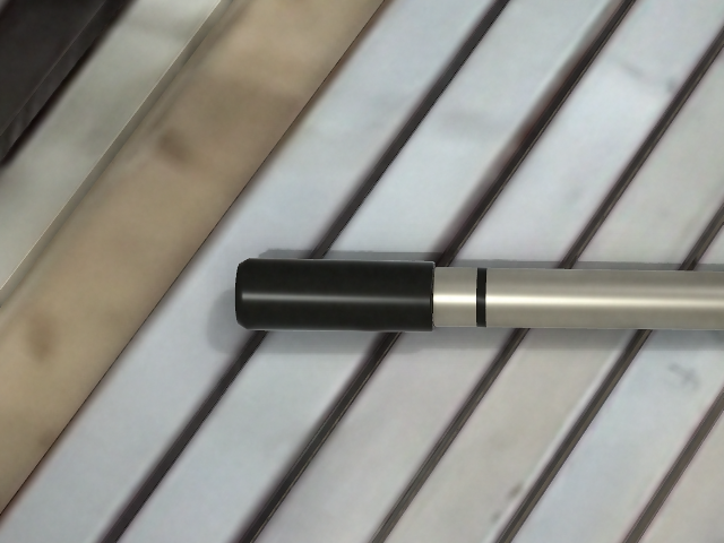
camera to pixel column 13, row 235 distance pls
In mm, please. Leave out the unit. 517
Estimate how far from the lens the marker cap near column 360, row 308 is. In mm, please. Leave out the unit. 489
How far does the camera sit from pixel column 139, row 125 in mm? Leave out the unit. 532
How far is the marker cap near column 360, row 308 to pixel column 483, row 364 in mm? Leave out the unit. 29
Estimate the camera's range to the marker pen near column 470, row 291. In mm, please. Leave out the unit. 488
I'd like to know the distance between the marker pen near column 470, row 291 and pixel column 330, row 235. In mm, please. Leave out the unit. 40
